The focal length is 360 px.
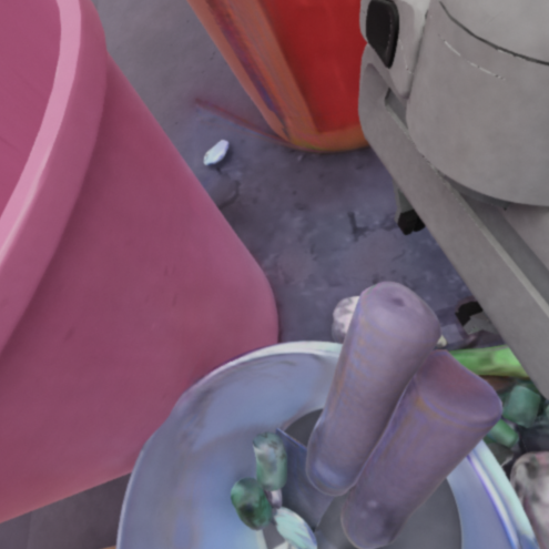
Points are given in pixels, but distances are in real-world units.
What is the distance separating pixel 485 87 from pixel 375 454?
135 millimetres

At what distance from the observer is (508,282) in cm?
15.2

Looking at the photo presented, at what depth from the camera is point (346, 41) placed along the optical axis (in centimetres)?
25.9

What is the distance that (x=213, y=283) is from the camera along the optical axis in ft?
0.66

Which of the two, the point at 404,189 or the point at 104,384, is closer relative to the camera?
the point at 104,384

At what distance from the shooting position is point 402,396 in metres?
0.13

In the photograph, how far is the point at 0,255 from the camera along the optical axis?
3.38 inches

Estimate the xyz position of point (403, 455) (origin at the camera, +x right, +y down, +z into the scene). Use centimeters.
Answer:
(4.5, 6.4, 12.7)

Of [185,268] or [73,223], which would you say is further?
[185,268]

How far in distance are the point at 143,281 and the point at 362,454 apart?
4.49 inches

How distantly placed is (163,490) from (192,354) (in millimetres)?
87

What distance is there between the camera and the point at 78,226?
0.11 metres

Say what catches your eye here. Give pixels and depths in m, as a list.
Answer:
- purple cylinder [408,460]: 0.125 m
- cut stalk [275,450]: 0.216 m
- purple rod [385,335]: 0.105 m

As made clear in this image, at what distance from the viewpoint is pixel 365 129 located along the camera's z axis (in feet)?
0.77

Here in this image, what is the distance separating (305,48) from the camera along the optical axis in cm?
26.6

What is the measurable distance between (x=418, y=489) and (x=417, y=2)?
0.562 feet

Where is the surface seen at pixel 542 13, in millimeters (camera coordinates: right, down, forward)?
(60, -58, 79)
